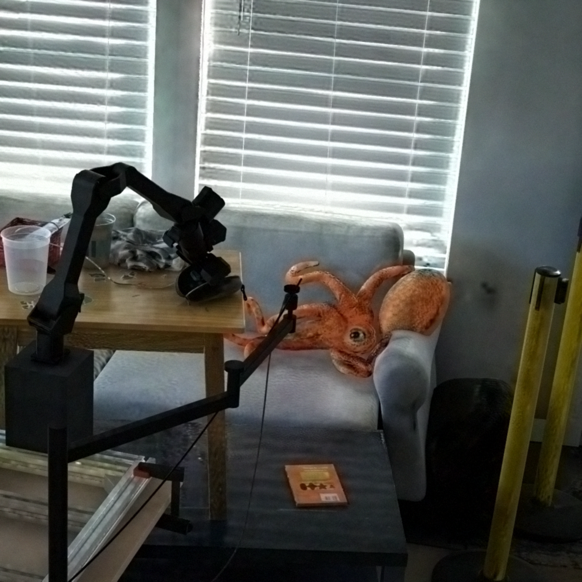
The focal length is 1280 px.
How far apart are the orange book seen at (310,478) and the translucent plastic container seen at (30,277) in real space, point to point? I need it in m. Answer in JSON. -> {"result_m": 0.90}
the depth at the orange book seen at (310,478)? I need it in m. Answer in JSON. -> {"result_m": 3.33}
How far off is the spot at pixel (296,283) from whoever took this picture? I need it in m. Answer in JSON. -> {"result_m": 3.98}
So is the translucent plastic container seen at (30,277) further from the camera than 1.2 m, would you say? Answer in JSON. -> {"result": true}
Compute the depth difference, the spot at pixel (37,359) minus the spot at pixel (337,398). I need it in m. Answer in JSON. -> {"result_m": -1.10}
